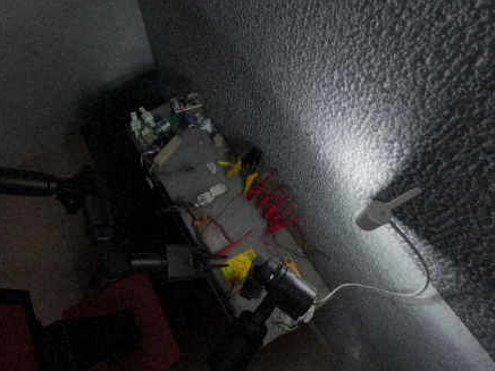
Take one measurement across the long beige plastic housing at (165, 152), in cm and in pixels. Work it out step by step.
Real size ≈ 14.1 cm
Opposite edges: (154, 164), (180, 138)
Apparent size = √((180 − 154)² + (164 − 138)²) = 37 px
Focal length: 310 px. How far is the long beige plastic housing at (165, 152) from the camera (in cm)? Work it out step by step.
Distance from the camera = focal length × real size ÷ apparent size = 310 × 14.1 ÷ 37 = 118.1 cm
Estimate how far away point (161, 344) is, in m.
1.528
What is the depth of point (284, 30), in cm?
61.0
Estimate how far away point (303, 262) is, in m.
1.060
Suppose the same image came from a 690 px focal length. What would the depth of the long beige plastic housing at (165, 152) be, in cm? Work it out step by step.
Distance from the camera = focal length × real size ÷ apparent size = 690 × 14.1 ÷ 37 = 262.9 cm
